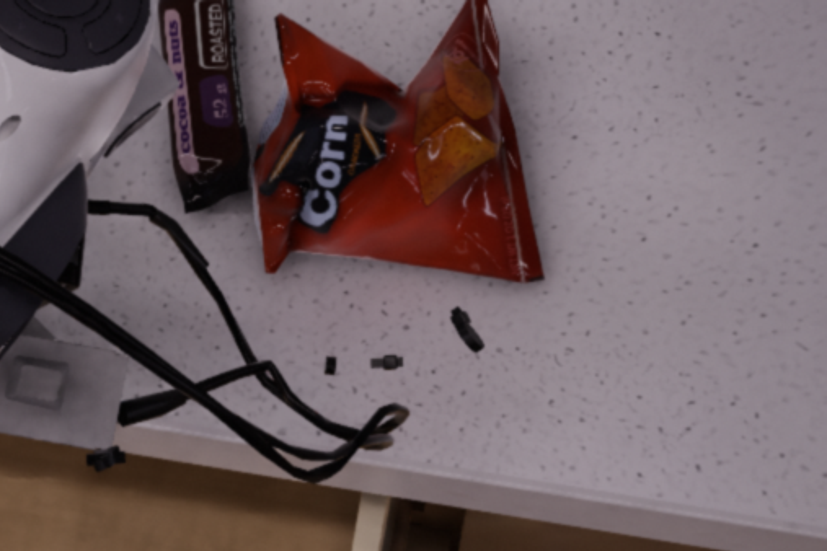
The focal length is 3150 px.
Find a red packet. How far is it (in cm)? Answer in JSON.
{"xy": [397, 162], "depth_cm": 140.4}
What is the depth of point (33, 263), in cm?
106.5
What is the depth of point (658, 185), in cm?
146.3
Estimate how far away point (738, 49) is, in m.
1.49
